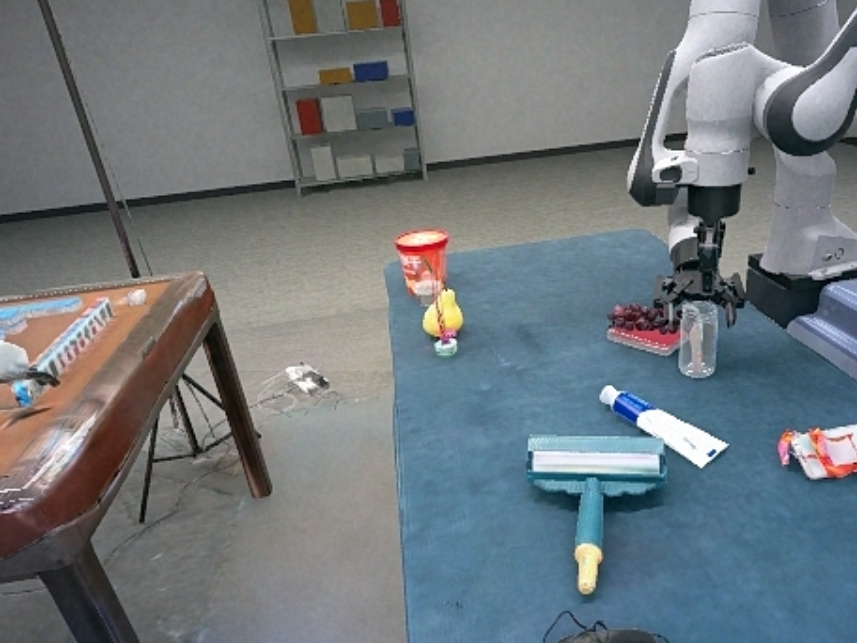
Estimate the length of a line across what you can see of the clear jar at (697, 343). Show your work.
Real span ≈ 12.4 cm
Opposite edges: (696, 377), (700, 301)
Span in pixels = √((700 − 696)² + (377 − 301)²) = 76 px
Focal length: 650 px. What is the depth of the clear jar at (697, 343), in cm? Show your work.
Distance = focal length × real span / span in pixels = 650 × 12.4 / 76 = 106.1 cm
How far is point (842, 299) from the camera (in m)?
1.249
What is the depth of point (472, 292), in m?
1.491
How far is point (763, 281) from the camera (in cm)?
142.9
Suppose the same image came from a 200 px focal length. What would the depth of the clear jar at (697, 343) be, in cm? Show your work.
Distance = focal length × real span / span in pixels = 200 × 12.4 / 76 = 32.6 cm
